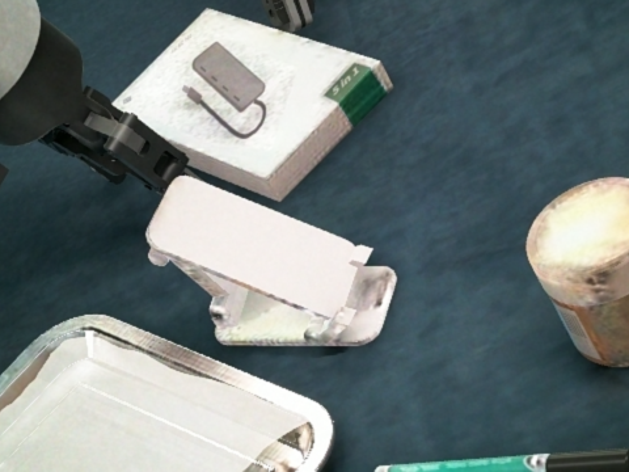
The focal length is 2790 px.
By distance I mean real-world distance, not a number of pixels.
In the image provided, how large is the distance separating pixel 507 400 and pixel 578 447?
0.201ft

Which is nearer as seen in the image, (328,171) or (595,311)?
(595,311)

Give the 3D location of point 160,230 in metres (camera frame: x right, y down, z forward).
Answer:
(-0.084, -0.003, 1.532)

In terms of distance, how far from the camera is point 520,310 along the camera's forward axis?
152.8cm

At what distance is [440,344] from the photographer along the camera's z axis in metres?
1.54

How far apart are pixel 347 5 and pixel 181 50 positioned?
0.366 ft

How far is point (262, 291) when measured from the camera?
1543mm

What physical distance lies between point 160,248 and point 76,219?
24.8 centimetres

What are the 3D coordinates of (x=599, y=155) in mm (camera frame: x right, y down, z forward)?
(163, -46, 1594)

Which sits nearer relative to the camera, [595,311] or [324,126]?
[595,311]

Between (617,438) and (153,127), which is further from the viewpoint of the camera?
(153,127)

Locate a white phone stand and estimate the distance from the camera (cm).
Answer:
(262, 283), 154.5 cm

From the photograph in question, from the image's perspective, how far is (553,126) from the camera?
5.350ft

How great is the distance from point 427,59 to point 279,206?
13.6 cm

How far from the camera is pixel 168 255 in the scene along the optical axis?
1.53 meters

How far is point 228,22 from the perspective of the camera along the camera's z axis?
1.81m

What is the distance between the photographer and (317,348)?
1.58m

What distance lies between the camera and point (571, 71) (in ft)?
5.45
